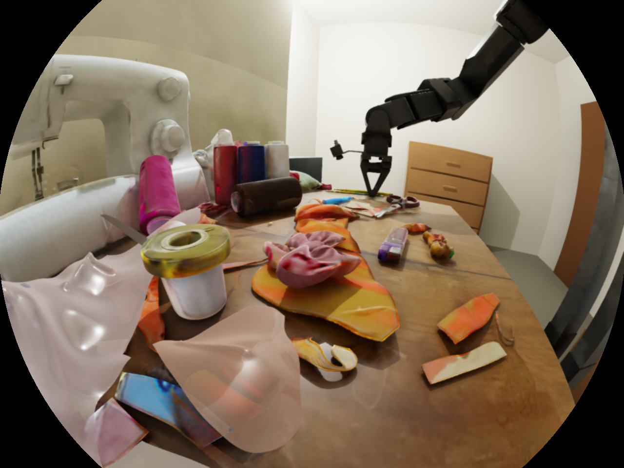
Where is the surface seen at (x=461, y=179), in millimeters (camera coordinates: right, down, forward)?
(1448, -530, 1701)

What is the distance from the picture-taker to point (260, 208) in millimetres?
305

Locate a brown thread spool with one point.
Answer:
(252, 202)

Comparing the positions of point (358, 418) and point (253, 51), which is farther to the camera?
point (253, 51)

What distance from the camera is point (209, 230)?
0.129m

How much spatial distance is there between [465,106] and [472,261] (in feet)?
1.683

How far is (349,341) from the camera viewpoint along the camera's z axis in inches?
4.33

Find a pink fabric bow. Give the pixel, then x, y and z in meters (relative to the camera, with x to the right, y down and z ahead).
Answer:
(314, 252), at (0.002, 0.013, 0.155)

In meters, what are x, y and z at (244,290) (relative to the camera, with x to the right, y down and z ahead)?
(-0.049, 0.042, 0.150)

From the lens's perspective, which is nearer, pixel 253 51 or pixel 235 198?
pixel 235 198

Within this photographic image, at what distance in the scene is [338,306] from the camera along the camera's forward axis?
122 mm

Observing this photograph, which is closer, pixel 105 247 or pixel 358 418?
pixel 358 418

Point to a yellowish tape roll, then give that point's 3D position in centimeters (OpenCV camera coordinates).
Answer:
(159, 257), at (-7.8, 1.2, 9.2)

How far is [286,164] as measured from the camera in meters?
0.380

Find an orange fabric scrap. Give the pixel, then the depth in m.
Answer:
(474, 314), 0.115 m

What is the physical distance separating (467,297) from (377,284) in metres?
0.082

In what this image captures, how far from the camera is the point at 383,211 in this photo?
343 millimetres

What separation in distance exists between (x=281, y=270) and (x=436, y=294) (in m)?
0.122

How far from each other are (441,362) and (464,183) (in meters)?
2.218

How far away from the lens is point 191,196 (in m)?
0.338

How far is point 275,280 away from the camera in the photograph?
0.154 meters
